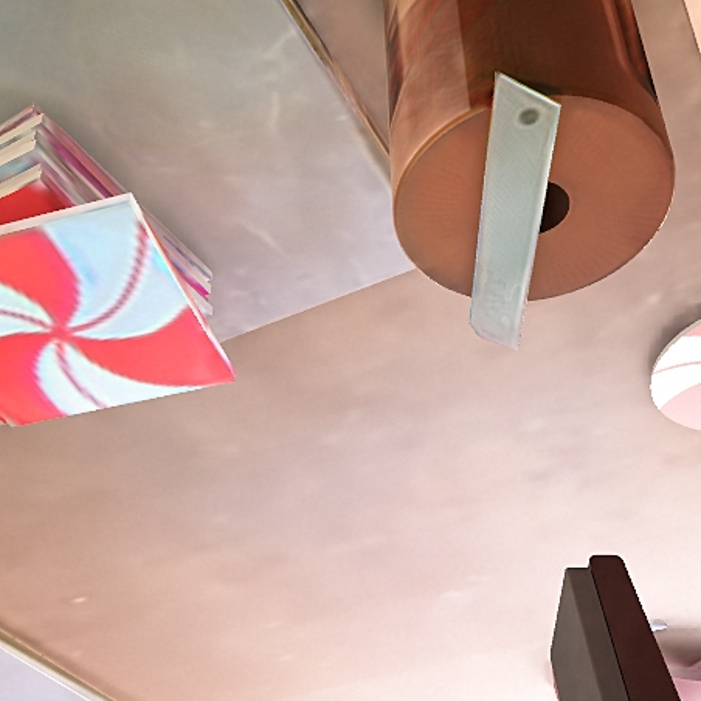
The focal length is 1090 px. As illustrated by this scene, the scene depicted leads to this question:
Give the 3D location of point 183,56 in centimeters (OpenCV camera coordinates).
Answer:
(-5.6, -9.8, 36.3)

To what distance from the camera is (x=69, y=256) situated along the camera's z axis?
376 millimetres

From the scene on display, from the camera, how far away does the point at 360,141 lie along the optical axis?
39.3 cm

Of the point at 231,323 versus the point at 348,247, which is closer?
the point at 348,247

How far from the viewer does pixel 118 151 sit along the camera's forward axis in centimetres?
39.2

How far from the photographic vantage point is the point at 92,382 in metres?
0.429

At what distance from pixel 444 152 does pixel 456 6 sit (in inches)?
1.89

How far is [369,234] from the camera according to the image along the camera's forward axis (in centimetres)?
42.8

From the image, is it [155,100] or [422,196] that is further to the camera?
[155,100]

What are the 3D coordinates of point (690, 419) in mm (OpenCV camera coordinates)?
(169, 34, 544)

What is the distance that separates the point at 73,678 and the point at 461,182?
59.2 centimetres

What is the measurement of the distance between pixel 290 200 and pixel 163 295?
0.062 m

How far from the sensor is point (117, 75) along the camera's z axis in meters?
0.368

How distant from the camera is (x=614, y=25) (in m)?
0.307

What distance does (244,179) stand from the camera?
404 mm

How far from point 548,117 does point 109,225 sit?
0.514 feet

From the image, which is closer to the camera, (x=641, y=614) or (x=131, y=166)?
(x=641, y=614)
